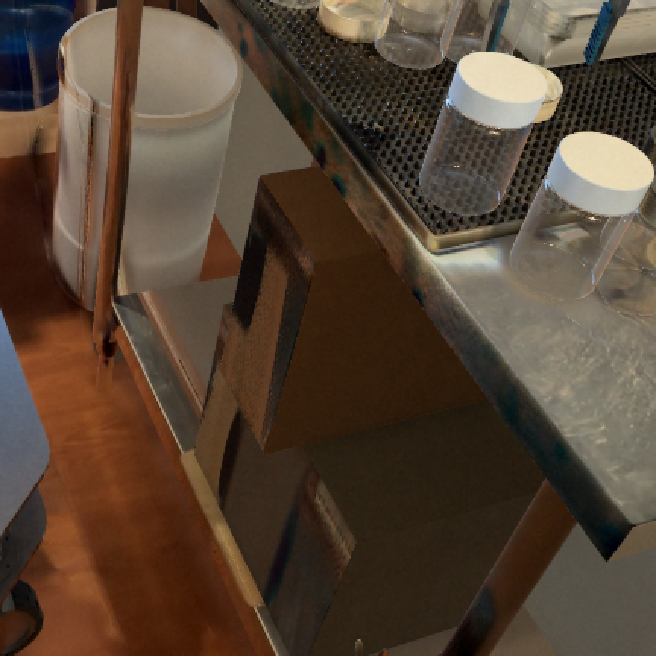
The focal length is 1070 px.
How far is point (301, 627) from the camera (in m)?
1.248
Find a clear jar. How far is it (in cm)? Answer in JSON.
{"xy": [573, 264], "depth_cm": 70.6}
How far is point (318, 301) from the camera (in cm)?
97.3
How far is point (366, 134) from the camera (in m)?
0.832
